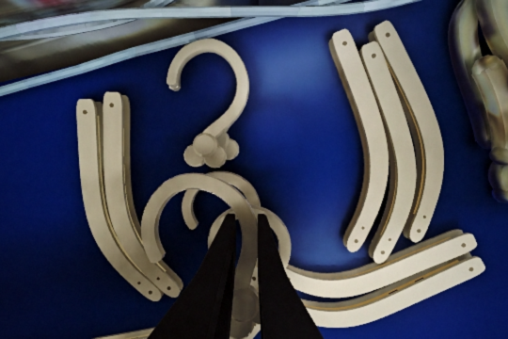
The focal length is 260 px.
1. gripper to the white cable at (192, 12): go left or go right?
left
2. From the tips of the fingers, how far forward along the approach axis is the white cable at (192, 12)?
3.7 inches
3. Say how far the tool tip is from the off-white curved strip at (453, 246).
5.0 inches
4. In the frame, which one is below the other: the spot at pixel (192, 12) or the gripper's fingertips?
the gripper's fingertips
